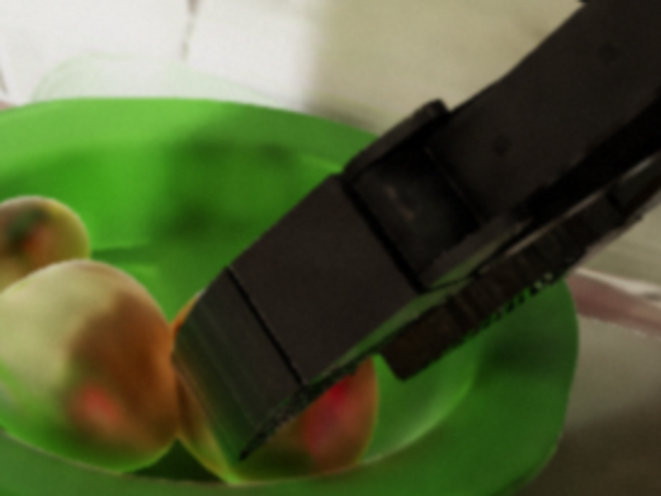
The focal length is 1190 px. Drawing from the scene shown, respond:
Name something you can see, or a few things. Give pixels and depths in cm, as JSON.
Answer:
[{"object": "rounded oval produce", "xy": [107, 400], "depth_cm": 28.1}]

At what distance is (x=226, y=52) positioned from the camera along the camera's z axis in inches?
17.47

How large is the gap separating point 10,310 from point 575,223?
0.138m

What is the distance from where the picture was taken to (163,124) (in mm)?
407

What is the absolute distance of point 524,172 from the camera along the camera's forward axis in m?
0.205

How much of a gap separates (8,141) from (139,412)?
13.7cm

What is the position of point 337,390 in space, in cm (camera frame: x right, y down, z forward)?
(0.1, 3.3, 27.9)

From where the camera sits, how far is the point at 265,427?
0.778 feet

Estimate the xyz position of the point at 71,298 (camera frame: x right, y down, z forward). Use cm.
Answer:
(-6.3, 1.3, 28.8)

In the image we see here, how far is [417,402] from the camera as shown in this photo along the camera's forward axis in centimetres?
33.7

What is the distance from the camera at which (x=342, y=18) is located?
42.5 cm

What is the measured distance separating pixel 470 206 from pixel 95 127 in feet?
0.711

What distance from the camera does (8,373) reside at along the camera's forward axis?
0.284 meters

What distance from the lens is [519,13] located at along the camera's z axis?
0.408m

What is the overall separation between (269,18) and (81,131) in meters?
0.086
